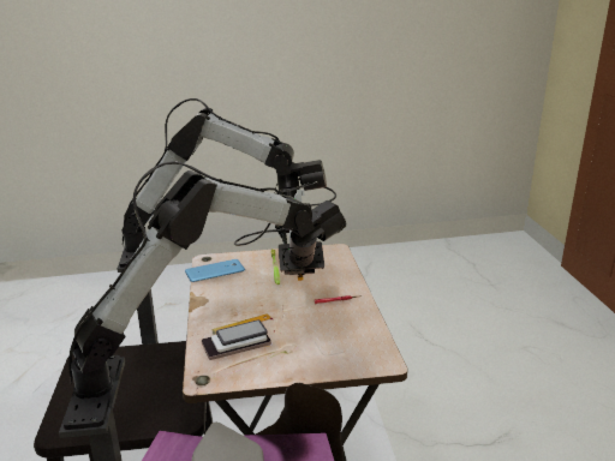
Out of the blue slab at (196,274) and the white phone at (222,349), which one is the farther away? blue slab
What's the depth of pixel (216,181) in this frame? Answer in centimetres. 112
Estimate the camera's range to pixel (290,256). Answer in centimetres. 132
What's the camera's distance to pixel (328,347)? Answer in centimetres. 128
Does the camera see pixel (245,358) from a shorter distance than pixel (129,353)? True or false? true
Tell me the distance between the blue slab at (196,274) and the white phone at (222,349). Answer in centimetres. 37
